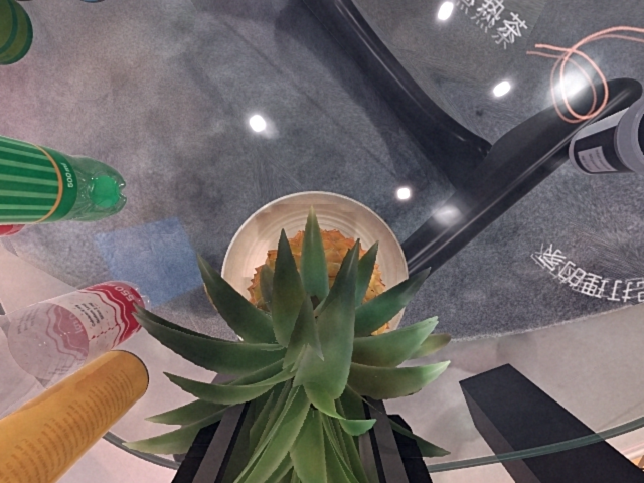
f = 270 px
- in-plane offset from the gripper's centerline to the green soda bottle near column 28, row 166 (m): left by 0.199 / up by 0.097
- fingertips to the green soda bottle near column 28, row 166 along approach axis (m): 0.117
